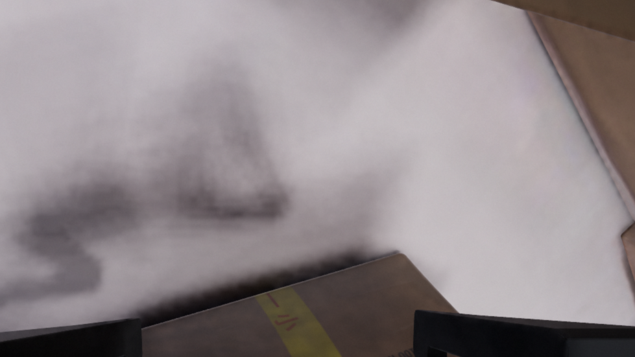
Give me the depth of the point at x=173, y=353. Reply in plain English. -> The point at x=173, y=353 lies at roughly 6.9 in from the camera.
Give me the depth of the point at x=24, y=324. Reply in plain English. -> The point at x=24, y=324 lies at roughly 6.3 in from the camera.
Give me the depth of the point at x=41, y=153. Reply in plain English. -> The point at x=41, y=153 lies at roughly 5.2 in from the camera.
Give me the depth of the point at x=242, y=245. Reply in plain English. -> The point at x=242, y=245 lies at roughly 7.5 in from the camera.
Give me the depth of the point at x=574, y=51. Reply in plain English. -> The point at x=574, y=51 lies at roughly 7.9 in from the camera.
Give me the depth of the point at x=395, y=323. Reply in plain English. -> The point at x=395, y=323 lies at roughly 7.8 in from the camera.
